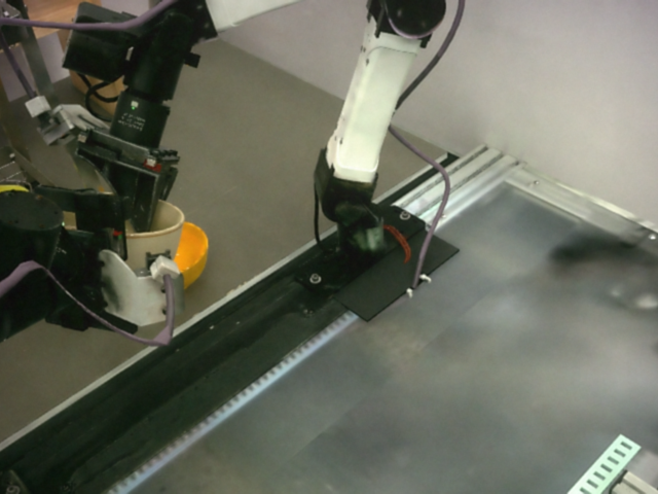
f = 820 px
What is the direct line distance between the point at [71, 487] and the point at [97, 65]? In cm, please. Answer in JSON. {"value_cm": 45}
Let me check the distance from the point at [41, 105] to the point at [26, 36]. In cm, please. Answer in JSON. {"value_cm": 9}
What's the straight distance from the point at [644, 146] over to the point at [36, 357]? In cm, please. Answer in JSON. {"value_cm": 84}
